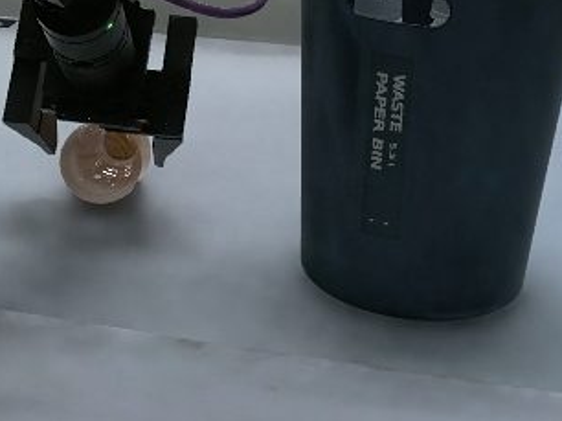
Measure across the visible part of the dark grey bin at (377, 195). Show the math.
Real span ≈ 16.6 cm
Edges: (301, 113), (559, 113)
Apparent span = 559 − 301 = 258 px
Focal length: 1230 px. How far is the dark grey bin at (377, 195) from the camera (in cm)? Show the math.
Distance = focal length × real span ÷ apparent span = 1230 × 16.6 ÷ 258 = 79.1 cm
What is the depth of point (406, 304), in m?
0.815
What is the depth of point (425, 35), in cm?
73.9
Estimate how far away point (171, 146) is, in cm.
92.0
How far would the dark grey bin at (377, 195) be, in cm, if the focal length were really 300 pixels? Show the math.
Distance = focal length × real span ÷ apparent span = 300 × 16.6 ÷ 258 = 19.3 cm
